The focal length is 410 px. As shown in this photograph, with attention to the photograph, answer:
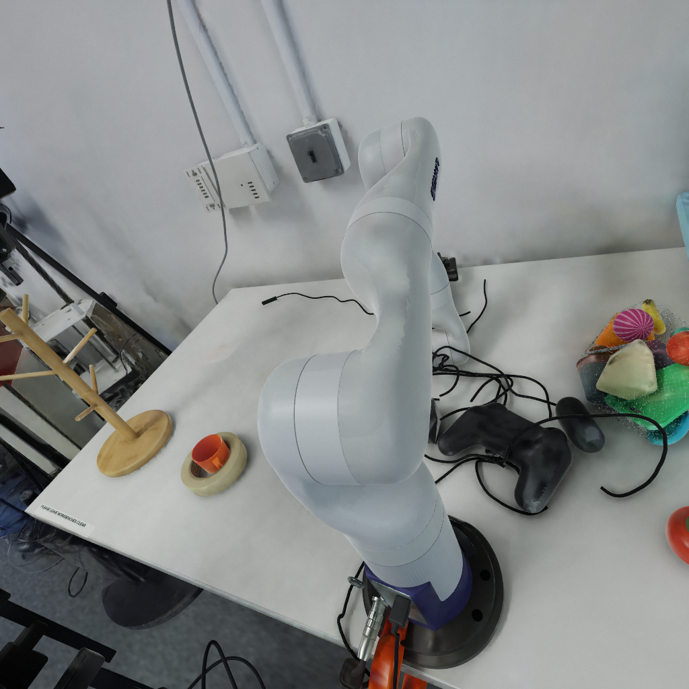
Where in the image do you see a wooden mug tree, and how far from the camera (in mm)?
(125,440), 851 mm

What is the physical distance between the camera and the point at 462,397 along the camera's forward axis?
2.165 feet

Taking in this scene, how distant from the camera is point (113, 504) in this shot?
2.441ft

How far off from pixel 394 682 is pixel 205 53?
1.051 metres

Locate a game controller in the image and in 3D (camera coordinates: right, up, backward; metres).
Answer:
(539, 476), at (0.229, -0.155, -0.478)

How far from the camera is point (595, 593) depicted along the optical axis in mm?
413

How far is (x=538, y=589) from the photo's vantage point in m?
0.431

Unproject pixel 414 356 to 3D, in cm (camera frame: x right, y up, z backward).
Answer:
(4.6, -0.8, -27.0)

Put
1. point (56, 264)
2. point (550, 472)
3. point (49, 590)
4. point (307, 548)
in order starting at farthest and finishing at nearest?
1. point (49, 590)
2. point (56, 264)
3. point (307, 548)
4. point (550, 472)

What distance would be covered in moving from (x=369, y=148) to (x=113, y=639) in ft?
5.705

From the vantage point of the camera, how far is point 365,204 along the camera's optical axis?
0.408 meters

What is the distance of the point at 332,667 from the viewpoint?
3.671 feet

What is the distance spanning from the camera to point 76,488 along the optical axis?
2.672ft

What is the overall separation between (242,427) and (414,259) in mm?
558

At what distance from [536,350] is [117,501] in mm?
791

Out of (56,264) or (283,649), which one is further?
(56,264)

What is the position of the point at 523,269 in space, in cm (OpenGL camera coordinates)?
(38.0, 16.0, -86.5)

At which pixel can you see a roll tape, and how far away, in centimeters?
(218, 480), 66.5 centimeters

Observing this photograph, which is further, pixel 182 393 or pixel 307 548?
pixel 182 393

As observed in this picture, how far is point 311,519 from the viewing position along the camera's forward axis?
0.584 meters
